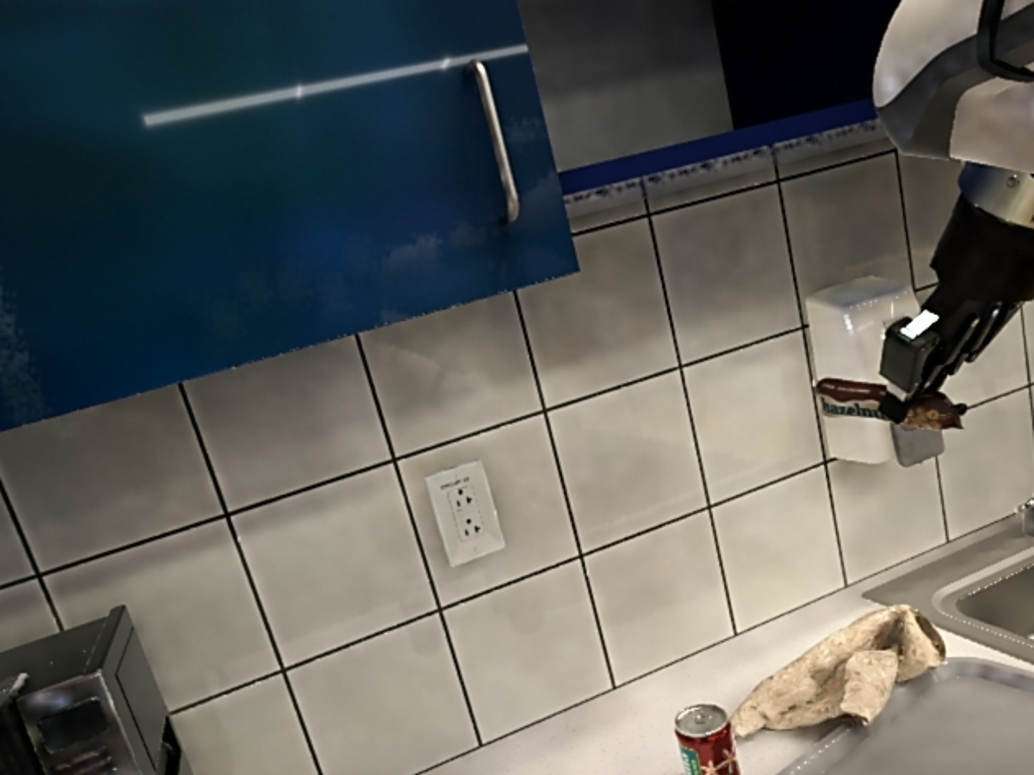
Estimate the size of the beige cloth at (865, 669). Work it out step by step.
True size ≈ 22.5 cm
Edges: (776, 730), (932, 624)
Size in pixels = √((932 − 776)² + (730 − 624)²) = 189 px
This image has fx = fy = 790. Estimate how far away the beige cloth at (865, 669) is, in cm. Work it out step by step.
Depth = focal length × true size / size in pixels = 790 × 22.5 / 189 = 94.0 cm
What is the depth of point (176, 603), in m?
0.903
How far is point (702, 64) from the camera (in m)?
0.992
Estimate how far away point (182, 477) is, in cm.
88.5
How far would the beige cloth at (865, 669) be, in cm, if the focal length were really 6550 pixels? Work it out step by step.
Depth = focal length × true size / size in pixels = 6550 × 22.5 / 189 = 779.8 cm
